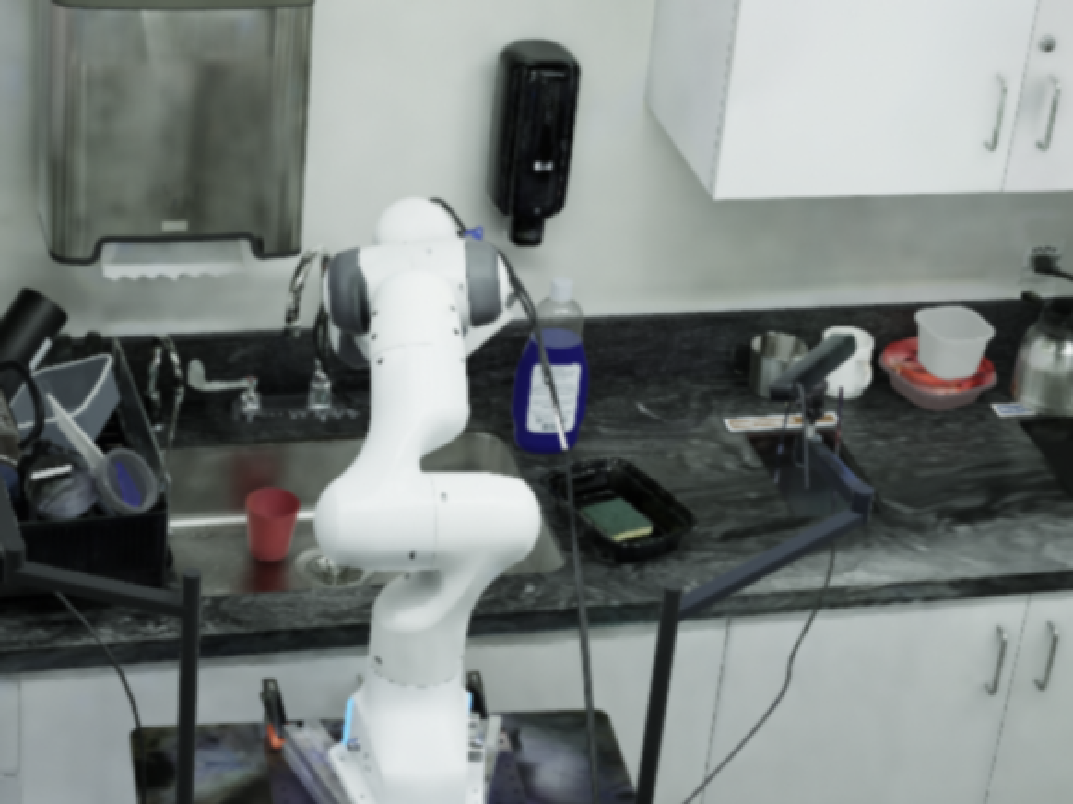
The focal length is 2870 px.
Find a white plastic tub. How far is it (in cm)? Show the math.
Pixel: (961, 345)
Edges: (918, 345), (991, 339)
Size in pixels = √((991 − 918)² + (345 − 339)²) = 73 px
Real size ≈ 11.5 cm
Depth = focal length × real size ÷ size in pixels = 2870 × 11.5 ÷ 73 = 452.1 cm
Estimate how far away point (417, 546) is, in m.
3.216
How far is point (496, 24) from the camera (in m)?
4.036
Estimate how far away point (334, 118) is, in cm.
403.6
